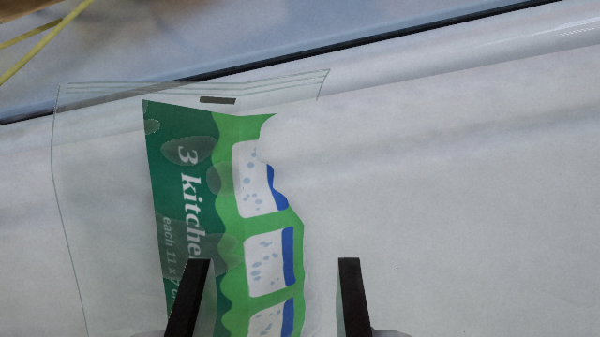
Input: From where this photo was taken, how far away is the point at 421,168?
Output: roughly 6.9 inches
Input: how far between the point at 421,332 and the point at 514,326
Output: roughly 1.5 inches
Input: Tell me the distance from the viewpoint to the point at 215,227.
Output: roughly 6.9 inches
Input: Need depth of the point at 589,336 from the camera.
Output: roughly 8.6 inches
